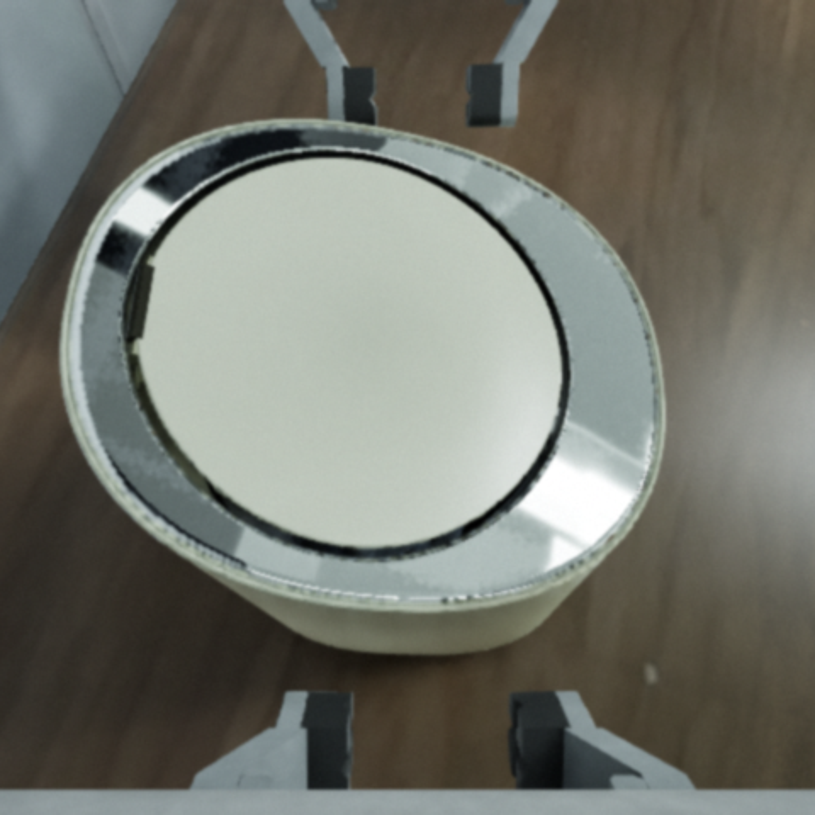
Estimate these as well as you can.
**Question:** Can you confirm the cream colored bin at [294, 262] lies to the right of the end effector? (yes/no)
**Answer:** No.

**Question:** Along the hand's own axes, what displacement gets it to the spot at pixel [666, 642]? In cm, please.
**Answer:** 9.7 to the right, then 3.5 down, then 11.4 forward

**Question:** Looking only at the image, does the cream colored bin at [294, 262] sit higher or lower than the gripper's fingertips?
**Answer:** Higher.

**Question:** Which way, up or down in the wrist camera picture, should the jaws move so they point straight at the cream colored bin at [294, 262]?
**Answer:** up

